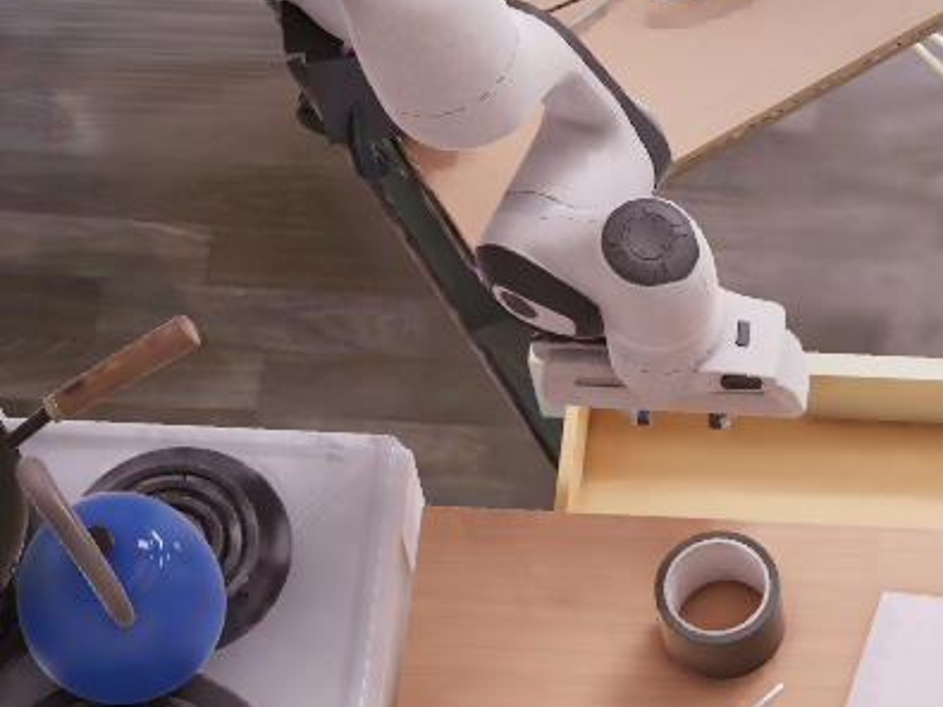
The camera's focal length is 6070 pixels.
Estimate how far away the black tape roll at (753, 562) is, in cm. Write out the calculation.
Physical size ≈ 11.0 cm
Edge pixels: (705, 533), (737, 677)
Size in the image = sqrt((737 - 705)^2 + (677 - 533)^2) = 148 px
Depth = focal length * physical size / size in the image = 6070 * 11.0 / 148 = 451.1 cm
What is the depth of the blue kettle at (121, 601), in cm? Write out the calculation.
Physical size ≈ 15.7 cm
Edge pixels: (121, 492), (121, 704)
Size in the image = 704 - 492 = 212 px
Depth = focal length * physical size / size in the image = 6070 * 15.7 / 212 = 449.5 cm
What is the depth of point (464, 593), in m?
4.55
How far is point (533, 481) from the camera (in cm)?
559.5
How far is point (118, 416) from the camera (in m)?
5.66
